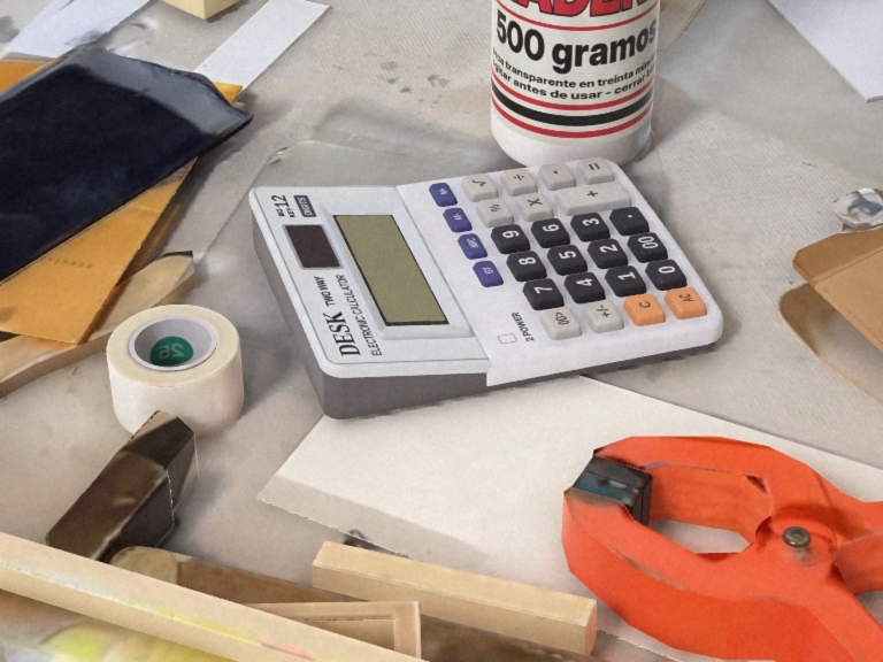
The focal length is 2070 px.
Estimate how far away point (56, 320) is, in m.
0.690
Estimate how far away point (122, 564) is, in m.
0.586
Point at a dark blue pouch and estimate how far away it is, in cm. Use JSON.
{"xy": [104, 112], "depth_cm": 78.7}
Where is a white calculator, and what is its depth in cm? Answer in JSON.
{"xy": [394, 341], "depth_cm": 65.9}
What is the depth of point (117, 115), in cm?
78.5
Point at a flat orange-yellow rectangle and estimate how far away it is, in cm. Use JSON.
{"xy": [87, 269], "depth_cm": 71.2}
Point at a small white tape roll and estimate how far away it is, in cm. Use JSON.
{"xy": [178, 343], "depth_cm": 67.1}
